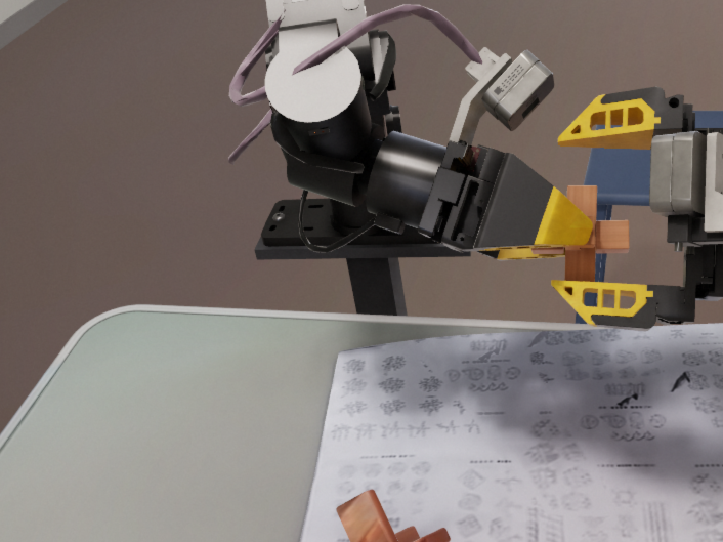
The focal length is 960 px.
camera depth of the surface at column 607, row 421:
0.700m
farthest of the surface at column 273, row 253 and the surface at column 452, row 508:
the surface at column 273, row 253
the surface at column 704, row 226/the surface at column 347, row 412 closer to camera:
the surface at column 704, row 226
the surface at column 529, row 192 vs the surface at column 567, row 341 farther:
the surface at column 567, row 341
